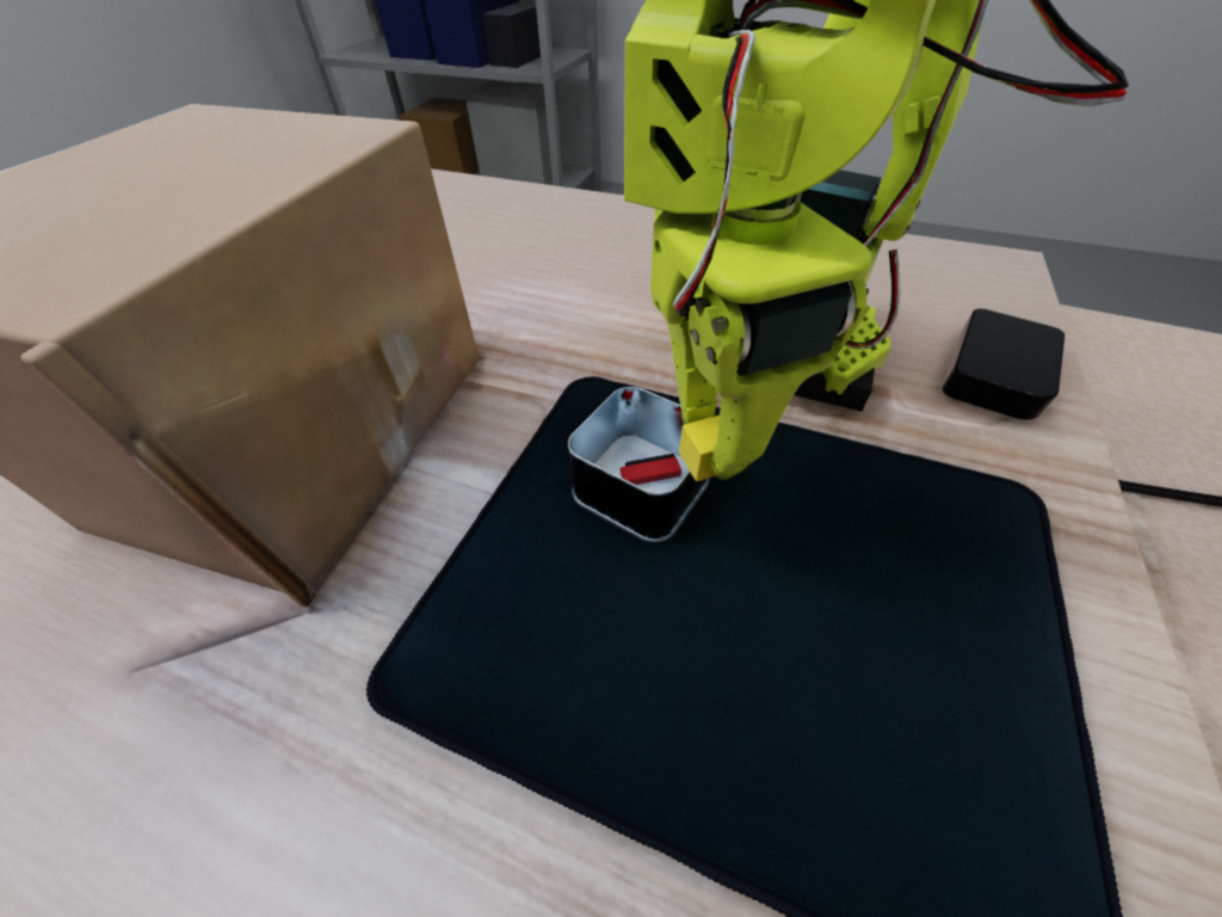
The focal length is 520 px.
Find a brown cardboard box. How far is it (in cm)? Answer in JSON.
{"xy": [260, 412], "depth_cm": 21.3}
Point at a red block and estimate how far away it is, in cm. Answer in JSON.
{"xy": [665, 469], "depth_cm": 29.4}
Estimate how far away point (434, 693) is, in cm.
22.6
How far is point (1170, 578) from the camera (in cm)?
30.9
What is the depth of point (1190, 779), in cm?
20.3
